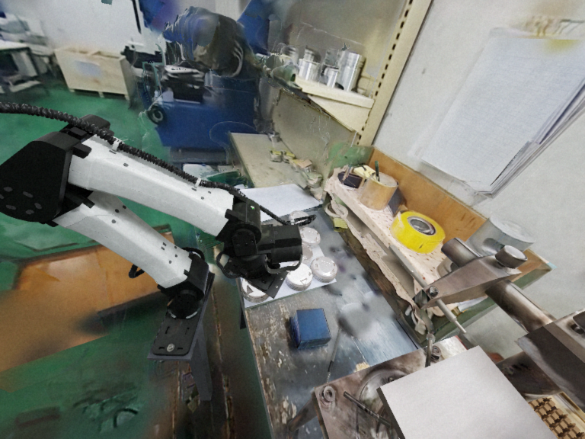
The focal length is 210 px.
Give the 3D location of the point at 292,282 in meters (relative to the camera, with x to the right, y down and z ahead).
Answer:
(0.001, 0.172, 0.588)

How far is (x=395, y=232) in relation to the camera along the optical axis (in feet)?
1.996

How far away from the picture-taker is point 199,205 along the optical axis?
29.8cm

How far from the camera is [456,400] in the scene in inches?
7.12

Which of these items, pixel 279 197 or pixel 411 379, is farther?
pixel 279 197

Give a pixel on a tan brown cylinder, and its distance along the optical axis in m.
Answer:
[381, 191], 0.668 m

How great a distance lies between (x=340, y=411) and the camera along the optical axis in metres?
0.248

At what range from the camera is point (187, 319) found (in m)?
0.477

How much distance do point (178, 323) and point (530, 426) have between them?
0.538 meters

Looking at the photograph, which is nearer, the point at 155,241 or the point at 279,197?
the point at 155,241

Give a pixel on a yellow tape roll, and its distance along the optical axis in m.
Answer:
[412,236], 0.568 m

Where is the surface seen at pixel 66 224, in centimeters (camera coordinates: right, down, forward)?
(-29.9, 0.7, 28.3)

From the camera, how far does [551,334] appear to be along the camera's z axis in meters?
0.188

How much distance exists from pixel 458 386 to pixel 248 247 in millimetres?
288

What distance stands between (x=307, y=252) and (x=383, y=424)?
0.466m

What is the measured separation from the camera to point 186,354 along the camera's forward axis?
1.426 feet

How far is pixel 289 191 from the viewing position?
1.036 metres

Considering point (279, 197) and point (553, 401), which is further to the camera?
point (279, 197)

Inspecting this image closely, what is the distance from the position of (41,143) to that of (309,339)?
0.518 meters
